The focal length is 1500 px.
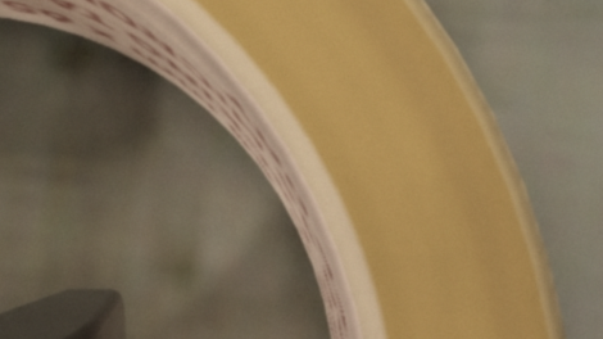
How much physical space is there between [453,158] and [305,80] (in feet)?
0.034

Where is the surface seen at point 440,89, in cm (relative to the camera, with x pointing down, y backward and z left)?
(-0.5, -9.3, -0.9)

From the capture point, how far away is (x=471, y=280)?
0.302ft

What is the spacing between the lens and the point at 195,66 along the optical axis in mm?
107

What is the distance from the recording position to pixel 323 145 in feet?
0.304

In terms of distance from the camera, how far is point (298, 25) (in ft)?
0.305

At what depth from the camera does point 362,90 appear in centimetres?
9.3

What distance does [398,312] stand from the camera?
0.092 m

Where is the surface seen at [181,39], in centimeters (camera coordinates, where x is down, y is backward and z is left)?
(-0.8, -9.7, 0.8)

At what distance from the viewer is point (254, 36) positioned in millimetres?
93

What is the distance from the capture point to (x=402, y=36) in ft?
0.305

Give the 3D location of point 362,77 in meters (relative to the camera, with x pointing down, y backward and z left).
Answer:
(-0.006, -0.093, -0.004)

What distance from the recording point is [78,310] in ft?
0.315

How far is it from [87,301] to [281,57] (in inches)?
0.84
